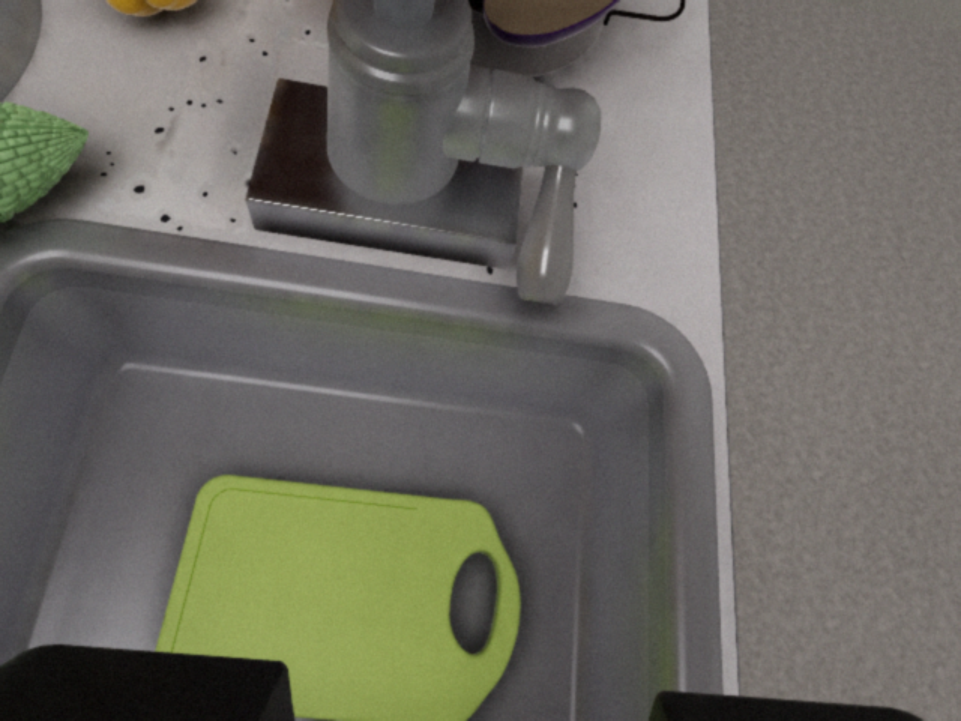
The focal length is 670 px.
At full length, the tap lever at [538, 263] measures close to 4 cm.
The tap lever at [538, 263] has a depth from the camera of 19 cm.
